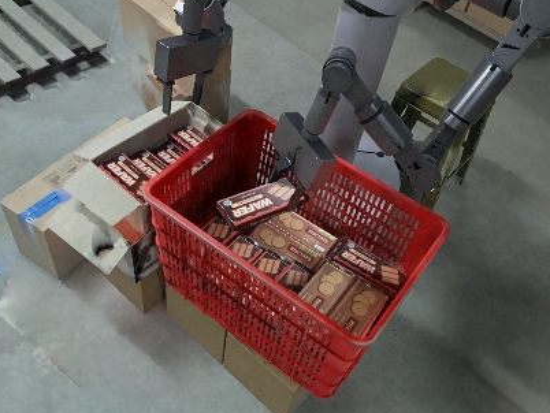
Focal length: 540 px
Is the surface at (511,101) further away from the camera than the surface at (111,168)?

Yes

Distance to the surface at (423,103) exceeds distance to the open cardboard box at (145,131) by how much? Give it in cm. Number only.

30

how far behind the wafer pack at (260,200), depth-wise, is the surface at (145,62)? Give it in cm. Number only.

97

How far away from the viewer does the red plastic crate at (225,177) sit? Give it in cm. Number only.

153

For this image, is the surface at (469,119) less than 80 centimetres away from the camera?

No

